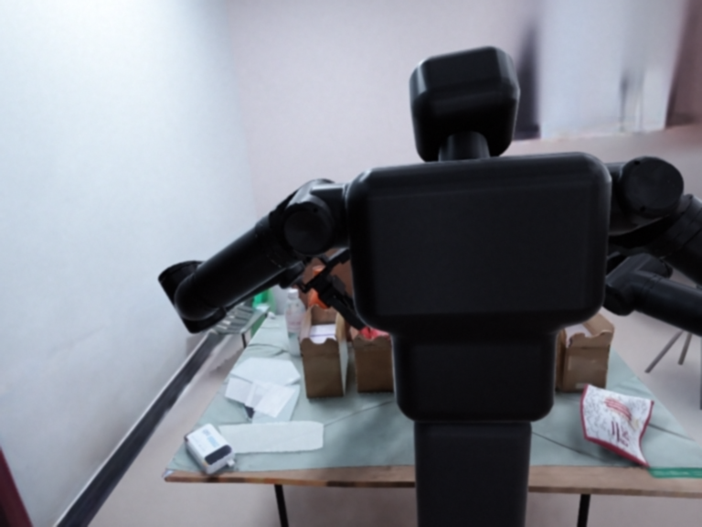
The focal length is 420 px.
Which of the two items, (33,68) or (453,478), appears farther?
(33,68)

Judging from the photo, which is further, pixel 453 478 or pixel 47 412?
pixel 47 412

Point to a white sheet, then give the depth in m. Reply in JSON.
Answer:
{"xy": [291, 435], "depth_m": 1.050}

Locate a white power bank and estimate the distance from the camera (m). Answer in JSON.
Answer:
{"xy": [210, 440], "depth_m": 1.026}

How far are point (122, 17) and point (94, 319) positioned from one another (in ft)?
4.376

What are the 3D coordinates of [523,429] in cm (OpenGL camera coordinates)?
(25.6, -24.6, -62.8)

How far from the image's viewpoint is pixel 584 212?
0.504 m

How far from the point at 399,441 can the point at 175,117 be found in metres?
2.100

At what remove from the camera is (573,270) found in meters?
0.522

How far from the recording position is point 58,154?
1.455 meters

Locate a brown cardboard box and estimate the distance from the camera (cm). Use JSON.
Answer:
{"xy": [330, 363], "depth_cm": 115.9}

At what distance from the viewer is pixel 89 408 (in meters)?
1.534

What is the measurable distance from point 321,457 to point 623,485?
63.2 centimetres

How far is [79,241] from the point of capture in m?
1.529

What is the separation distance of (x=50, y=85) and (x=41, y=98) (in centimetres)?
7.4

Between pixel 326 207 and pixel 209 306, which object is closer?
pixel 326 207

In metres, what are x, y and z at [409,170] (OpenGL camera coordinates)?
(0.075, 0.117, -0.535)

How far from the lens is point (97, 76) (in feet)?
5.516

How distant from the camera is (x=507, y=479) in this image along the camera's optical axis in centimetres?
65.2

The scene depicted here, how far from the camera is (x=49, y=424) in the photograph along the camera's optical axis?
1353mm
